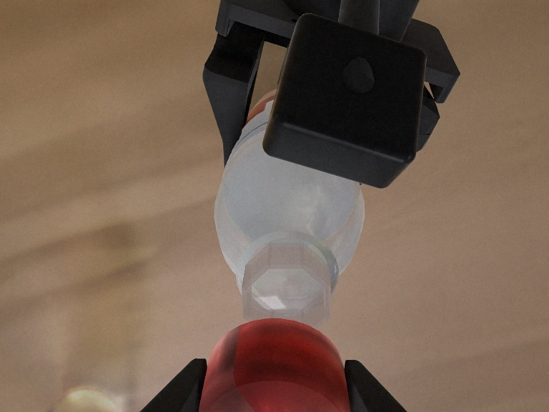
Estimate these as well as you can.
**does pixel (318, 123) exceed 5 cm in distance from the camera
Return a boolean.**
true

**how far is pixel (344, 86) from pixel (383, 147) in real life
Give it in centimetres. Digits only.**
2.1

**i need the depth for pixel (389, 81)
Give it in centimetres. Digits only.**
14.0

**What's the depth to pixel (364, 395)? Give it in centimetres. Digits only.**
8.7

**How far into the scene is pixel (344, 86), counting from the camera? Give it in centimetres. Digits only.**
13.7

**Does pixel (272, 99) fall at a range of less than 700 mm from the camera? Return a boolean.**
true

